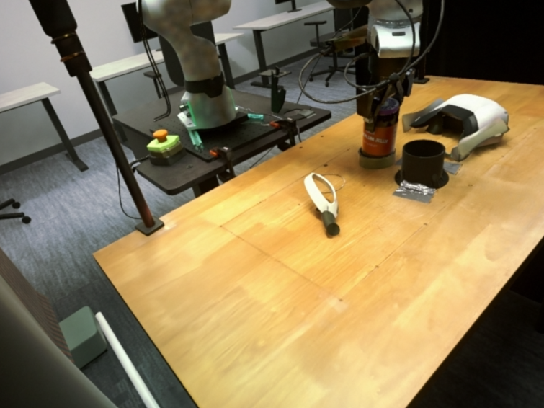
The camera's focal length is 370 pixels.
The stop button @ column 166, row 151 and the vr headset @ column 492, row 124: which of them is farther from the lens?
The stop button.
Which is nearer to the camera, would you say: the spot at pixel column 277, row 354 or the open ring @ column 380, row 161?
The spot at pixel column 277, row 354.
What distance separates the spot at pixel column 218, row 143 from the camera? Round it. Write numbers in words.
One hundred twelve centimetres.
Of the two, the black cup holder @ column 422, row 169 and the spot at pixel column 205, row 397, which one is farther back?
The black cup holder @ column 422, row 169.
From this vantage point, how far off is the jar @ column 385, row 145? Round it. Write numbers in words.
Seventy-nine centimetres.
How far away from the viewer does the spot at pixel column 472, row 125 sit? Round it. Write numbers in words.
Seventy-nine centimetres.
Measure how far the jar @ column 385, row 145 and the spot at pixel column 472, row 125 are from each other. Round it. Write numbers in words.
Nineteen centimetres.
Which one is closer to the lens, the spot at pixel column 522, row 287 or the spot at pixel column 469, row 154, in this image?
The spot at pixel column 469, row 154.
